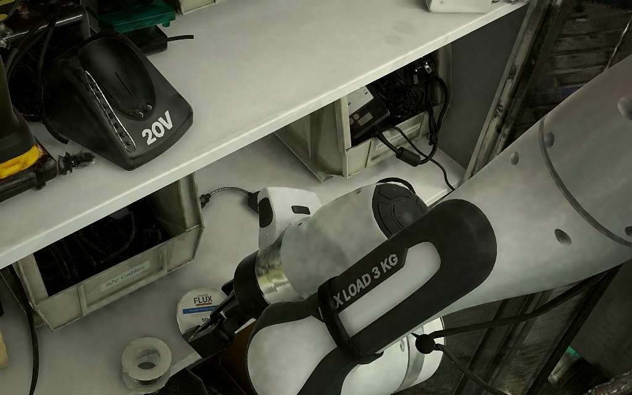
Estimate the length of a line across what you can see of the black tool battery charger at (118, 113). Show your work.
Actual span ≈ 11.0 cm
Opposite edges: (63, 53), (157, 156)
Apparent span = √((157 - 63)² + (156 - 53)²) = 139 px
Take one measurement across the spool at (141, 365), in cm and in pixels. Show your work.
Actual span ≈ 5.0 cm
Opposite edges: (122, 365), (169, 365)
Apparent span = 169 - 122 = 47 px
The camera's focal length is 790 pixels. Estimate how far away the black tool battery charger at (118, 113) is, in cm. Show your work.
Depth = focal length · actual span / apparent span = 790 · 11.0 / 139 = 62.5 cm
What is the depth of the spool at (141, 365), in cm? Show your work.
Depth = focal length · actual span / apparent span = 790 · 5.0 / 47 = 84.0 cm
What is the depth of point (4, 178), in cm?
59.1
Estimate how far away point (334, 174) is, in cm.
108.6
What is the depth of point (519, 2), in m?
0.89
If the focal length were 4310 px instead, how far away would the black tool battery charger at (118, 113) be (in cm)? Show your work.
Depth = focal length · actual span / apparent span = 4310 · 11.0 / 139 = 341.1 cm
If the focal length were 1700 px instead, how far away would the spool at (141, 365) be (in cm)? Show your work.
Depth = focal length · actual span / apparent span = 1700 · 5.0 / 47 = 180.9 cm
